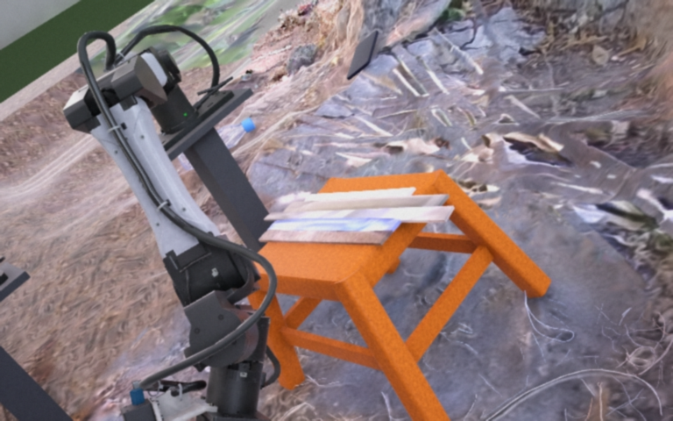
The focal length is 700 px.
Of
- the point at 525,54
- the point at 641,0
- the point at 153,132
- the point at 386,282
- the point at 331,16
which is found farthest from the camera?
the point at 331,16

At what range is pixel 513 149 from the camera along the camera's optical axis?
1231 mm

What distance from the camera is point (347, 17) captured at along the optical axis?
2.054 metres

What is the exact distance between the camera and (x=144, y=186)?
0.749 m

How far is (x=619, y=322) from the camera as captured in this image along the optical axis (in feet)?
2.916

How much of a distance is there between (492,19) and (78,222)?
1.332 metres

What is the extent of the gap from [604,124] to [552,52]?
0.425m

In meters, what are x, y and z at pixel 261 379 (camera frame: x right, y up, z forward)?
(-0.083, -0.186, 0.769)

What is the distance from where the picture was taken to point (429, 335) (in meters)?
0.868

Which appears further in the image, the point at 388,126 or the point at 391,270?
the point at 388,126

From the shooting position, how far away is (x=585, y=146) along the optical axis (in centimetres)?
116.9

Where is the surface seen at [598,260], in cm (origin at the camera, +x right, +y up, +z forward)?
(37.0, -7.1, 98.5)

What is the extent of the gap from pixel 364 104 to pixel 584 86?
49.5 cm

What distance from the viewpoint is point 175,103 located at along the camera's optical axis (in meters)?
1.118

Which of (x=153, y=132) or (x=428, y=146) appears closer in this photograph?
(x=153, y=132)

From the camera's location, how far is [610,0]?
150.6cm

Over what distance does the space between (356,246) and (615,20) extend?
94.9cm
